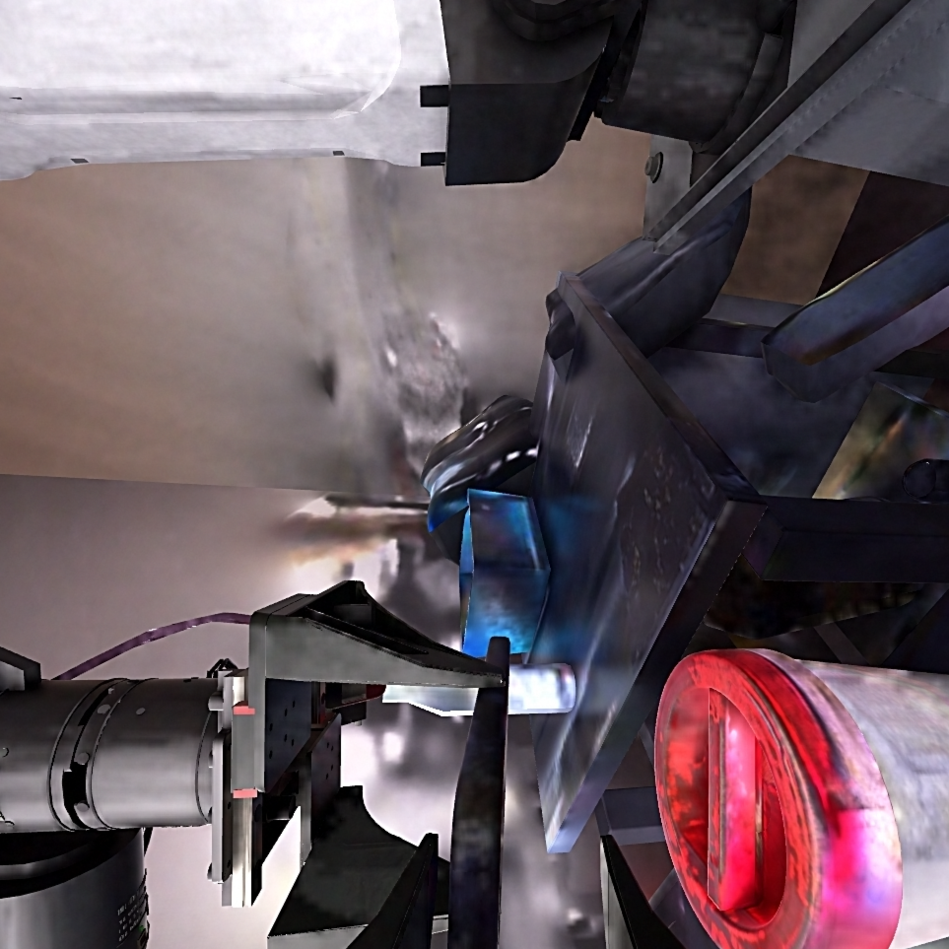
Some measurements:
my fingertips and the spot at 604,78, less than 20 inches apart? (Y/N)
Y
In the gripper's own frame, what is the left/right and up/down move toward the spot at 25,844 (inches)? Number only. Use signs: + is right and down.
[-7.9, 1.4]
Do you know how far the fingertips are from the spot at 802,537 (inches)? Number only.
12.0
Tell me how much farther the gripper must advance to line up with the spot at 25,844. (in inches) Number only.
3.0
